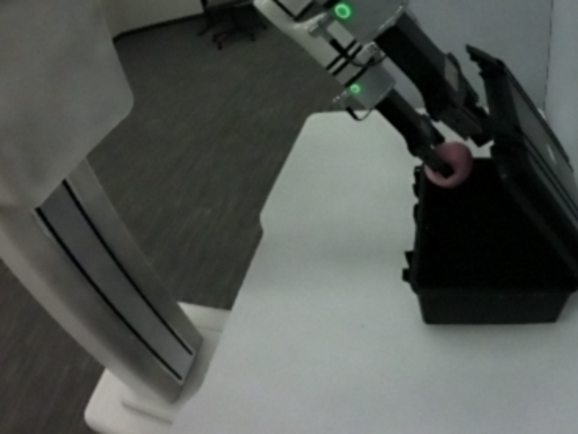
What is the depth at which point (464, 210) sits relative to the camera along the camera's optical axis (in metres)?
0.68

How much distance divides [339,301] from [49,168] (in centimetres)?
45.3

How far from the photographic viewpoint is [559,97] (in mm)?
722

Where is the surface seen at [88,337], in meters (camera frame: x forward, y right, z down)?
(0.803, -0.431, 0.255)

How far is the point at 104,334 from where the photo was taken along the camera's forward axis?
79.2 centimetres

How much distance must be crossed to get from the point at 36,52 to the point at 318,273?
530 mm

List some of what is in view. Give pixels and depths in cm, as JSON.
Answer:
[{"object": "pink peach", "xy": [461, 163], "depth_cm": 54.5}, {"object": "black box", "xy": [464, 268], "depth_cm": 59.1}]

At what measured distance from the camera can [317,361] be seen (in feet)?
1.86

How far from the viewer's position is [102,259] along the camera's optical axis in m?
0.79

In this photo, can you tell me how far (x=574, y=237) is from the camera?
0.36 meters

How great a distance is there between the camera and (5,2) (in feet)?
1.25

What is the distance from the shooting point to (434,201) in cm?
71.3

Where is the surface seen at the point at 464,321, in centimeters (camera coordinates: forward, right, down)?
(52.3, 23.2, 14.8)

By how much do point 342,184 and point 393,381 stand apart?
43.3cm

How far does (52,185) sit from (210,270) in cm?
135.6

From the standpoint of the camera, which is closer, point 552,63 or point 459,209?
point 459,209

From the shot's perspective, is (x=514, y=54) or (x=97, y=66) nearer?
(x=97, y=66)

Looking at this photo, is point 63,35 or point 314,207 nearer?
point 63,35
